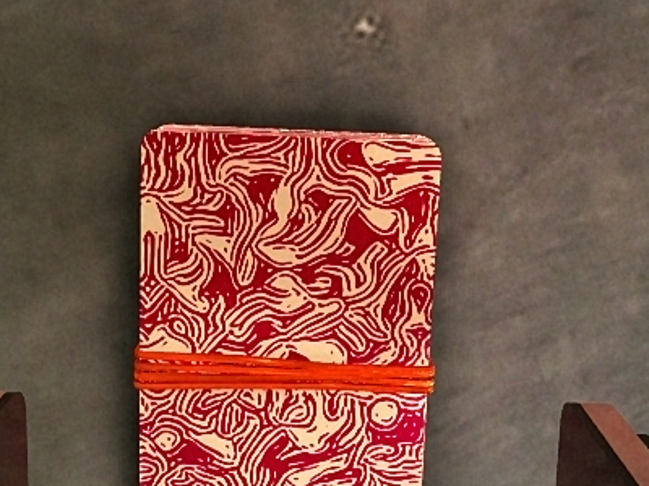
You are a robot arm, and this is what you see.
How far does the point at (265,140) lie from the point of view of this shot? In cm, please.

Maybe 17.5 centimetres.

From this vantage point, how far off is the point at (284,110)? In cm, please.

It's roughly 18.9 centimetres from the lens.

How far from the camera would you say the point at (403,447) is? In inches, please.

About 7.4 inches from the camera.

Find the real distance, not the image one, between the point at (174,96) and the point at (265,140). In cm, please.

Roughly 2.6 centimetres.

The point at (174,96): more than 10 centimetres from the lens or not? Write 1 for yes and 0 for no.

1

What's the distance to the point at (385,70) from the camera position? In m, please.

Approximately 0.187 metres.

